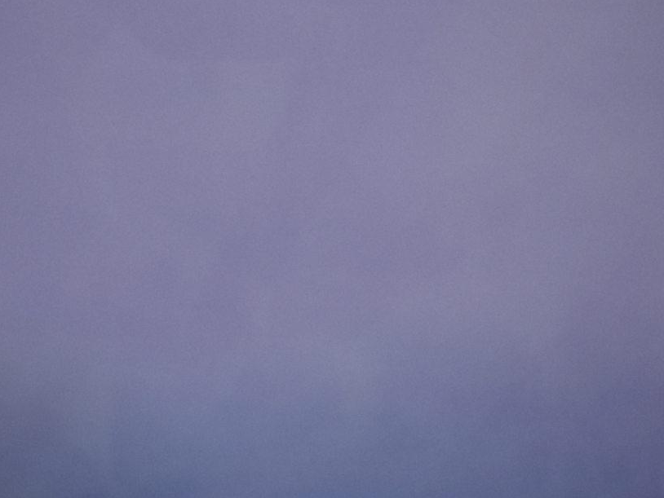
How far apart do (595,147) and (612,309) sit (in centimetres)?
2.8

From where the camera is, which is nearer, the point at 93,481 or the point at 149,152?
the point at 149,152

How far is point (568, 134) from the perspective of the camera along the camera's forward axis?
0.105 metres

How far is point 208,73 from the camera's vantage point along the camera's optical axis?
101mm

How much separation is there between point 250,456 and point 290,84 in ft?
0.219

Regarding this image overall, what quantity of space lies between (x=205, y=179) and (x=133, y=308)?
0.084 feet

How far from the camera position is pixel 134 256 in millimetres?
113

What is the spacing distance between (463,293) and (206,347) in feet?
0.142

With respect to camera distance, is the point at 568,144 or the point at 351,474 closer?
the point at 568,144

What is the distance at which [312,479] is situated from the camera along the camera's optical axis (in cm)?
13.1

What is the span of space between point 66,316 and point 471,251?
6.6 cm

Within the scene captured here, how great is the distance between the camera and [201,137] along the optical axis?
4.14 inches

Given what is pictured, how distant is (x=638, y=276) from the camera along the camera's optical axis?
11.4 centimetres

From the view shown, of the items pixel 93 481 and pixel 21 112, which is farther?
pixel 93 481

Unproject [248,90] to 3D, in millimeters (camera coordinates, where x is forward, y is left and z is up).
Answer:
(102, 12, 22)

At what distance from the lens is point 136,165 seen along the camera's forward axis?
0.107m

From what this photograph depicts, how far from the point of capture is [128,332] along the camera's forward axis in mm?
118

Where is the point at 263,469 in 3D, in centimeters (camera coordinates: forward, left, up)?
(13.0, 1.2, -4.0)

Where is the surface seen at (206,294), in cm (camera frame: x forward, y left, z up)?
(11.5, 2.0, -0.7)

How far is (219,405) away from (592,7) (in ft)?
0.278

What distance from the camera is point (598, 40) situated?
0.100 meters
